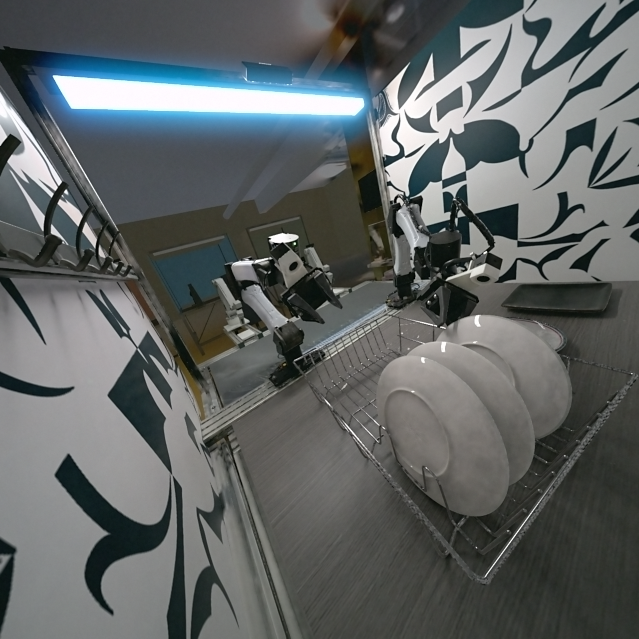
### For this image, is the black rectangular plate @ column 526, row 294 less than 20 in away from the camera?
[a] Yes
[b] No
[b]

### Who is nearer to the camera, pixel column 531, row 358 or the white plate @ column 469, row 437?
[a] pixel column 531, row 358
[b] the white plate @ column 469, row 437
[b]

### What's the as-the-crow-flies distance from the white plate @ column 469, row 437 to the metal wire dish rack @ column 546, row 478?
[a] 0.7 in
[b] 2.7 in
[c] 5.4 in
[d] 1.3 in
[b]

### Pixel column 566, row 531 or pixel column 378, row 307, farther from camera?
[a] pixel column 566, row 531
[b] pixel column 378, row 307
[b]

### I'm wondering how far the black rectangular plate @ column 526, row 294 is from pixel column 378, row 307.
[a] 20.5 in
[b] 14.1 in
[a]

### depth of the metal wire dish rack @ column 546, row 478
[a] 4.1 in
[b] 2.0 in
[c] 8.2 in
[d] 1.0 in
[c]

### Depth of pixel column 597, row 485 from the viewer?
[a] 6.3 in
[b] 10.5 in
[b]

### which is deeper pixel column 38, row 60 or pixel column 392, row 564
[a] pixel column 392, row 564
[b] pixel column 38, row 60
[b]

